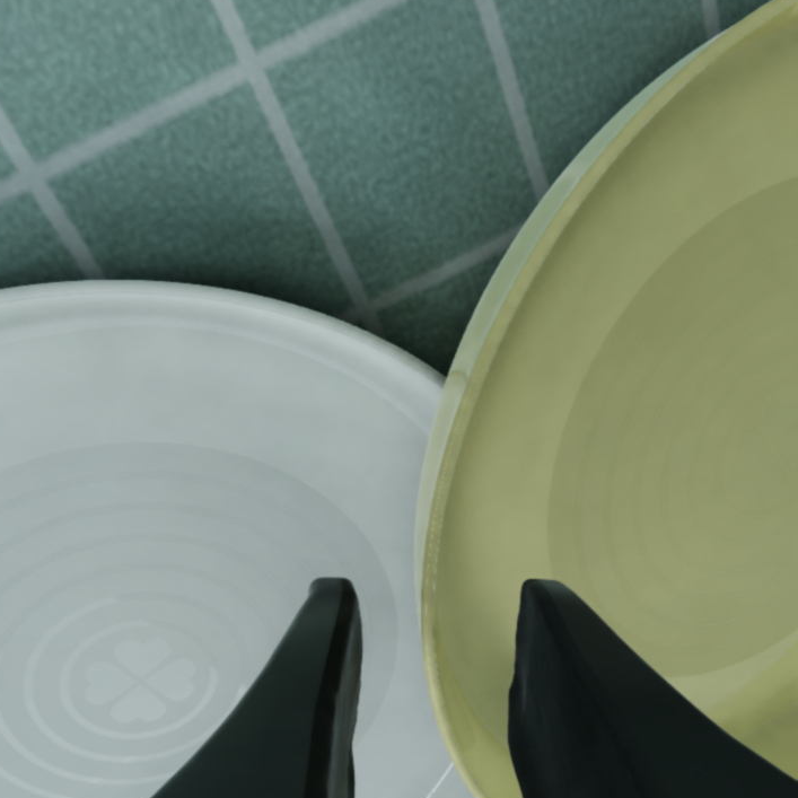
[request] Would a move to the left bring the gripper in line with point <123, 306>?
[reply] yes
[request] Does aligning the hand with point <733, 689> involve moving right?
[reply] yes
[request] Tell me the gap between the fingertips and point <633, 294>. (Unit: m) Just the number.
[reply] 0.070
[request] What up/down adjustment of the end effector, in its own frame, centers it on point <123, 306> in m? Just the number. Positive means down.
[reply] -0.038
[request] Along the gripper's forward direction, how far do the fingertips have left to point <123, 306> in m? Just the number.
[reply] 0.039
